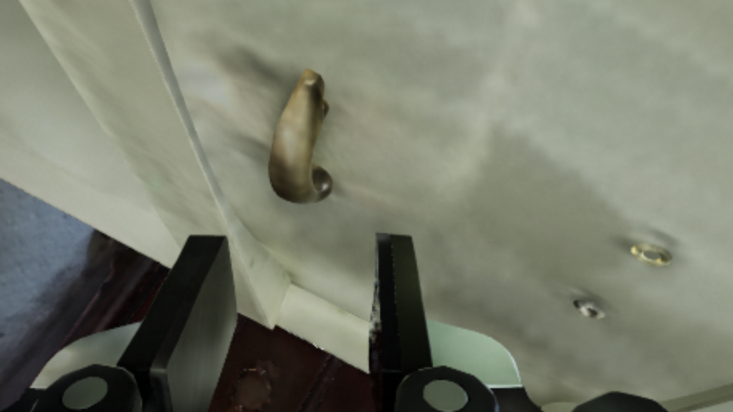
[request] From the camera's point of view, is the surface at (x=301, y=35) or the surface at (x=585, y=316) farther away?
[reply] surface at (x=585, y=316)
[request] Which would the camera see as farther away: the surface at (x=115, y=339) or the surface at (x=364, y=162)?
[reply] surface at (x=364, y=162)
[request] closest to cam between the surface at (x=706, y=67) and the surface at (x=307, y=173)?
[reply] surface at (x=706, y=67)
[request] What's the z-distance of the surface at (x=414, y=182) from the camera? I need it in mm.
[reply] 132
